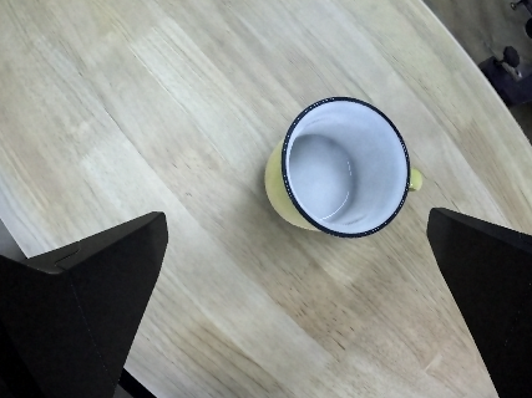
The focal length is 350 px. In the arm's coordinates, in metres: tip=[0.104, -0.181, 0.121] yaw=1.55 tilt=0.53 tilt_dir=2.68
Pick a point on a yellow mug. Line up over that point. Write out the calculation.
Yellow mug: at (320, 185)
Spot straight below the gripper: (232, 226)
Offset right in the picture ≈ 0.074 m
Offset up in the picture ≈ 0.035 m
Picture right, in the arm's axes = (cos(yaw), sin(yaw)) = (cos(1.55), sin(1.55)) = (0.021, 1.000)
Picture up, in the arm's axes = (-sin(yaw), cos(yaw)) = (-1.000, 0.021)
Move = offset right × picture right + offset up × picture up = 0.074 × (0.021, 1.000) + 0.035 × (-1.000, 0.021) = (-0.033, 0.075) m
Target = tip + move = (0.104, -0.181) + (-0.033, 0.075) = (0.071, -0.106) m
Distance to move = √((-0.033)² + 0.075²) = 0.082 m
Lined up to begin with (within 0.02 m)? 0.082 ≥ 0.02, so no
